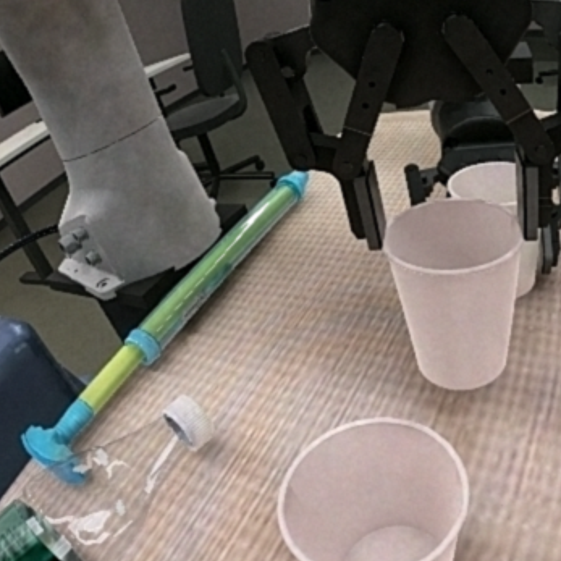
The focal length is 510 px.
What's the range from the camera to the paper cup at (469, 316)?
=> 21.5 cm.
Give me the depth of the clear plastic bottle at (23, 548).
=> 20.7 cm.
Hey, which is nearer the camera, the surface at (301, 256) or the surface at (28, 534)?
=> The surface at (28, 534).
How much is the distance from the paper cup at (469, 316) to the clear plastic bottle at (23, 548)?
=> 24.3 cm.
How far away does the surface at (422, 152) sit from the point where this was shot?
=> 60.1 cm.
What's the distance to the surface at (253, 417) from the camera position?
=> 32.1 cm.
The surface at (534, 183) is how far from the camera?
=> 19.0 cm.
Does the surface at (367, 99) fall at a range of less than 10 cm from the camera?
=> No.
